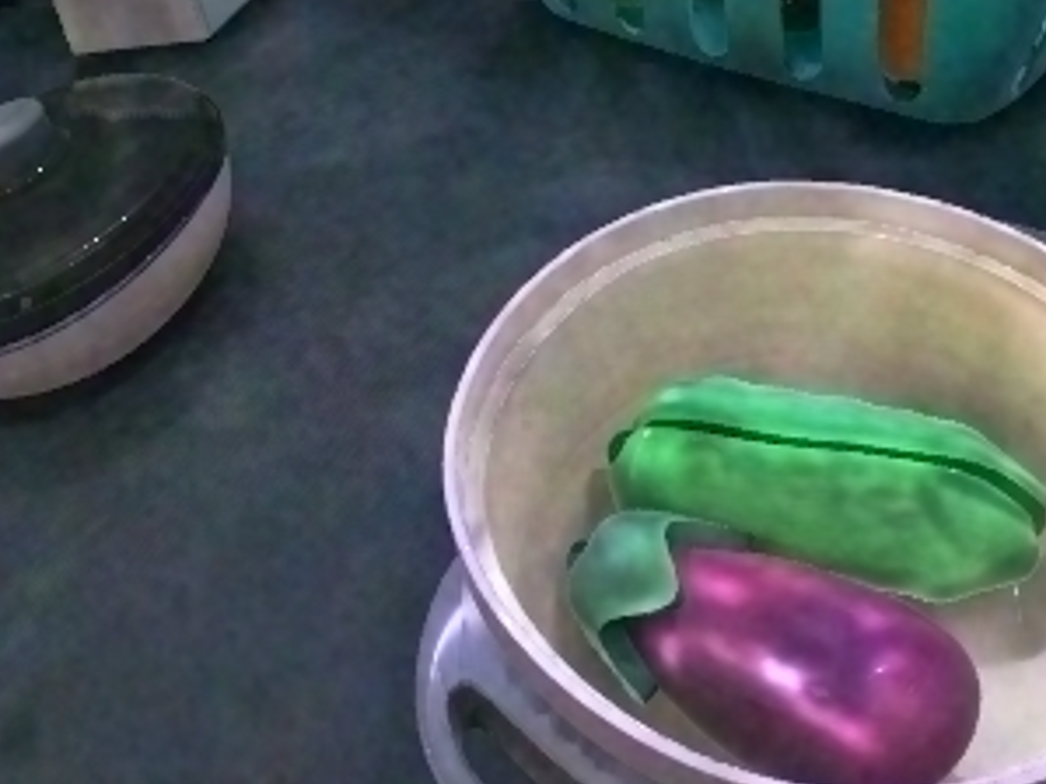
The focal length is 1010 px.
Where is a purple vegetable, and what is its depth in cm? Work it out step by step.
Position in the image: (711, 649)
Edges: (723, 752), (806, 564)
Span in pixels = sqrt((806 - 723)^2 + (752 - 564)^2) = 206 px
Physical span ≈ 3.2 cm
Depth = focal length * physical span / span in pixels = 1010 * 3.2 / 206 = 15.7 cm
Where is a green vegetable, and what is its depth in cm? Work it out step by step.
Position in the image: (837, 498)
Edges: (619, 431), (1038, 536)
Span in pixels = sqrt((1038 - 619)^2 + (536 - 431)^2) = 432 px
Physical span ≈ 7.5 cm
Depth = focal length * physical span / span in pixels = 1010 * 7.5 / 432 = 17.5 cm
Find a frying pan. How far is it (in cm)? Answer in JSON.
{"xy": [190, 257], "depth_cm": 23.4}
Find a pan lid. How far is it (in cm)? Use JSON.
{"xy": [50, 169], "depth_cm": 22.4}
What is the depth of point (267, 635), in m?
0.19
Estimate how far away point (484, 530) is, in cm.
14.2
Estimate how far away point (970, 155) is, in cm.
28.3
